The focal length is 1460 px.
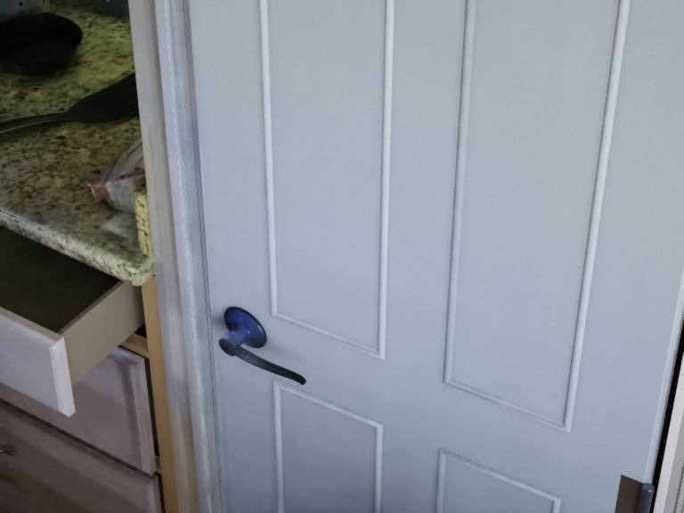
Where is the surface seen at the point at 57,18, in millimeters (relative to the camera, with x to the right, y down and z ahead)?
(-473, -396, 2434)

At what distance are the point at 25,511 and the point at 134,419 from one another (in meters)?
0.47

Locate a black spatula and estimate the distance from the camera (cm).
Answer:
[107,101], 228.0 cm

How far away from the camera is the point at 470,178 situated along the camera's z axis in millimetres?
1554

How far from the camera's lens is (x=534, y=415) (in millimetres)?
1694

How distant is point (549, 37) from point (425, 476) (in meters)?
0.67

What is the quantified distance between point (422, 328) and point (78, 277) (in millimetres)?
702

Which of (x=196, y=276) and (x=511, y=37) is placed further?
(x=196, y=276)

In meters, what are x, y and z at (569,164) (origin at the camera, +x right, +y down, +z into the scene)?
(0.229, -0.093, 1.476)

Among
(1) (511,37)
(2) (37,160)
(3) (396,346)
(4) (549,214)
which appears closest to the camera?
(1) (511,37)

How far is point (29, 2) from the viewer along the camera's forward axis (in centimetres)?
254.1

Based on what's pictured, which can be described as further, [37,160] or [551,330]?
[37,160]

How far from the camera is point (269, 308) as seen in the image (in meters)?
1.84

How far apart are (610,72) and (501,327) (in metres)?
0.37

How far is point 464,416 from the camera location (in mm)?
1761

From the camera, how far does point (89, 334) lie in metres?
2.03

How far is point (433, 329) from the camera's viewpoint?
170.7 centimetres

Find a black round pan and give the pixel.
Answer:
(49, 39)

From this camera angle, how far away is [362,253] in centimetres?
170.0
